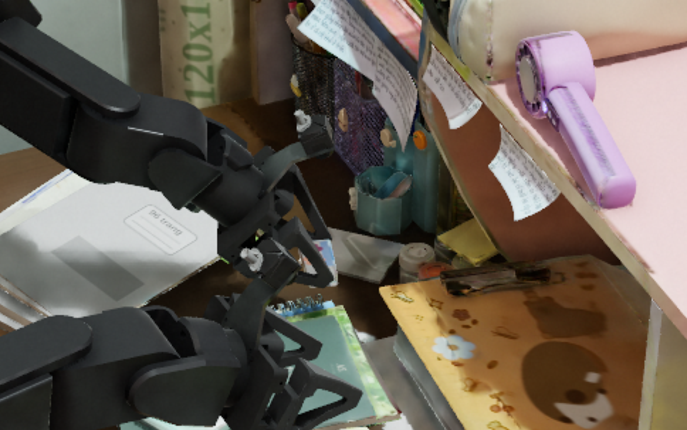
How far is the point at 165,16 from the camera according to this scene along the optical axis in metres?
2.337

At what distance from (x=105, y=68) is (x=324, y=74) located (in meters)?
0.299

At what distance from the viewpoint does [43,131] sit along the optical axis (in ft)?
6.244

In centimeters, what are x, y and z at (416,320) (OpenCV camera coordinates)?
(6.3, 9.1, 196.4)

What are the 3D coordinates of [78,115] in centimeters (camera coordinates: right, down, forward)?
(-21.9, -8.2, 188.0)

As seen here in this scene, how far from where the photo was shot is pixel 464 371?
1911mm

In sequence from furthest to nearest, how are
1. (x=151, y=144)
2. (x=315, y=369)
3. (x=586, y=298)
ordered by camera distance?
(x=586, y=298)
(x=151, y=144)
(x=315, y=369)

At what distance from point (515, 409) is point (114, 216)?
0.474 meters

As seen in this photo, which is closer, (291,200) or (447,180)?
(291,200)

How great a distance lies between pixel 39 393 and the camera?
152.3cm

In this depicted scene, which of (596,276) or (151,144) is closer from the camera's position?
(151,144)

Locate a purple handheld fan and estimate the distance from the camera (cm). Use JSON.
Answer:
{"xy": [551, 68], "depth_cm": 172.8}

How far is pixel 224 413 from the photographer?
1650mm

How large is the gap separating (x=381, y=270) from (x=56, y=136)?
1.258 feet

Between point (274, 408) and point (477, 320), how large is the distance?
0.376m

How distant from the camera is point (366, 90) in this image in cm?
220.6

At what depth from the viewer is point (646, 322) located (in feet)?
6.559

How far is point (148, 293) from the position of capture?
2065 millimetres
